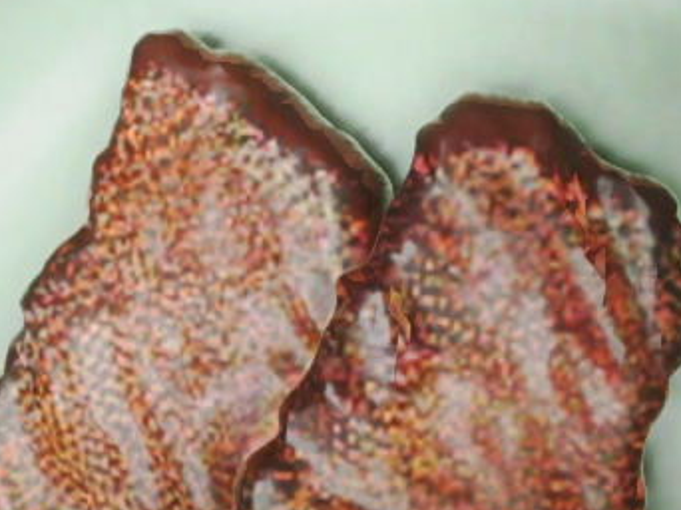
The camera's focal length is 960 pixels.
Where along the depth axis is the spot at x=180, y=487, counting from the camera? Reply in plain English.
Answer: Around 4.7 inches.
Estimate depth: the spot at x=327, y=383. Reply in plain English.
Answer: That's 4.2 inches.
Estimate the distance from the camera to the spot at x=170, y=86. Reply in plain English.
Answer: Around 4.7 inches.
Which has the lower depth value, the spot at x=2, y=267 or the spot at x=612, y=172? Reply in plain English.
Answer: It looks like the spot at x=612, y=172 is nearer.
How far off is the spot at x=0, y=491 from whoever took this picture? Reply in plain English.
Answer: The depth is 4.9 inches.
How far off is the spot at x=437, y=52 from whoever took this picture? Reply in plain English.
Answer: Its depth is about 4.9 inches.
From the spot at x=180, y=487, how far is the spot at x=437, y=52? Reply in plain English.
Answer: Roughly 2.5 inches in a straight line.
